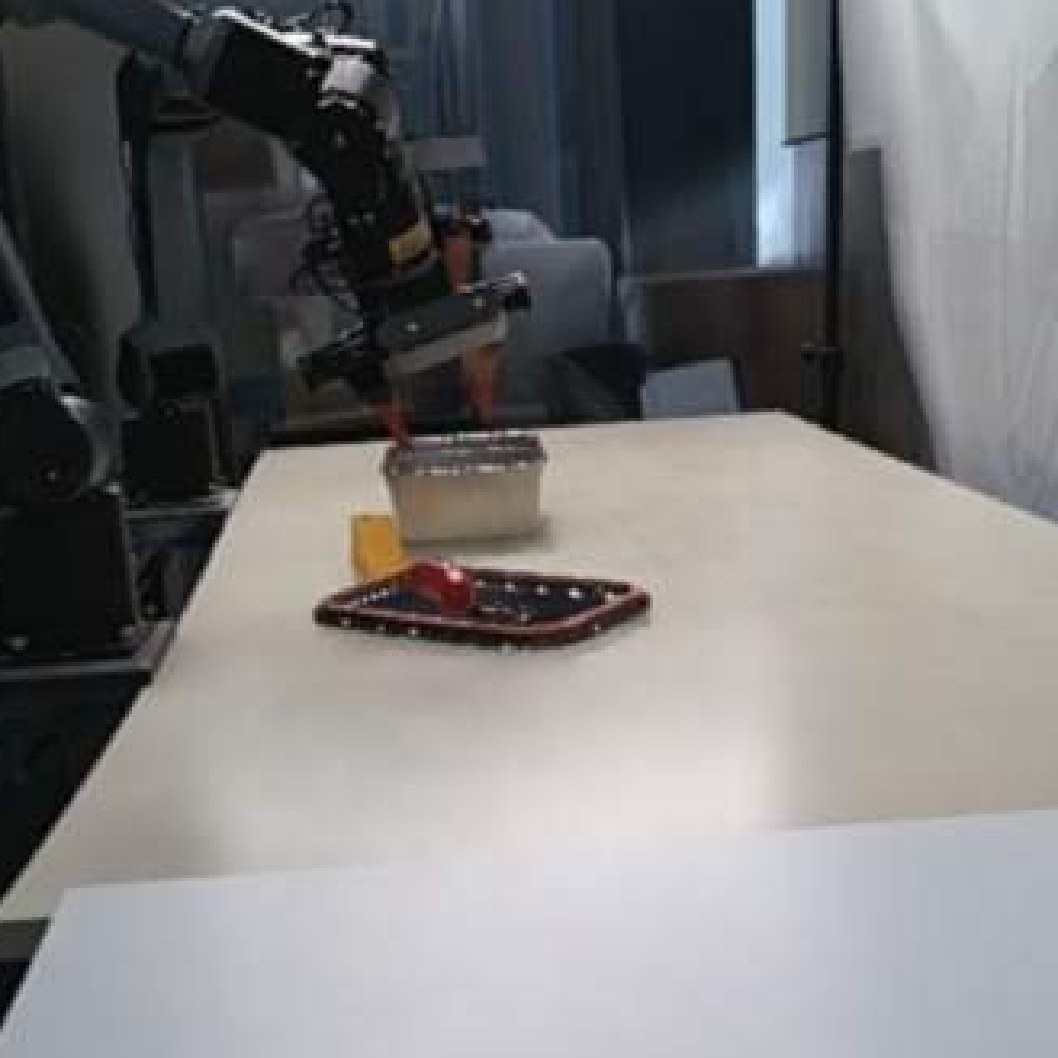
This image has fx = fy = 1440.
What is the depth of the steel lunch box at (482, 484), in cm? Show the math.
True size ~ 13.3 cm
Opposite edges: (389, 491), (539, 481)
Apparent size = sqrt((539 - 389)**2 + (491 - 481)**2) = 150 px
Distance = focal length * true size / apparent size = 1440 * 13.3 / 150 = 127.7 cm
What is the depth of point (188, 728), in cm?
82.9
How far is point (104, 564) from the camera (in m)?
0.922
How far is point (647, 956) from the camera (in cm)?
51.9
